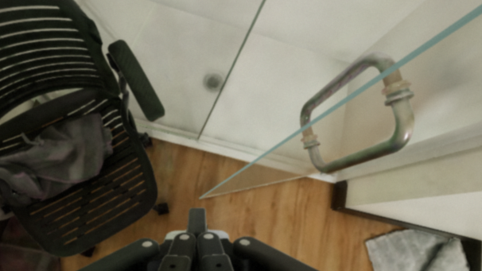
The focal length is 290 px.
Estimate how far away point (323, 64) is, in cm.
168.1
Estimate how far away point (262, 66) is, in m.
1.617
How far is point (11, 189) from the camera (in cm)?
87.1
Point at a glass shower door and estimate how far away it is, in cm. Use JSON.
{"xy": [426, 93], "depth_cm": 38.4}
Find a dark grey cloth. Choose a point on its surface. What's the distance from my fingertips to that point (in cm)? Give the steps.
Where the fingertips would meet: at (197, 222), depth ≈ 19.6 cm
Dark grey cloth: at (41, 168), depth ≈ 88.6 cm
Forward = object depth - fingertip depth = 88.6 - 19.6 = 69.0 cm
Right of the fingertips ≈ -48.7 cm
Down from the fingertips ≈ -6.0 cm
Distance = √(forward² + right² + down²) = √(69.0² + (-48.7)² + (-6.0)²) = 84.7 cm
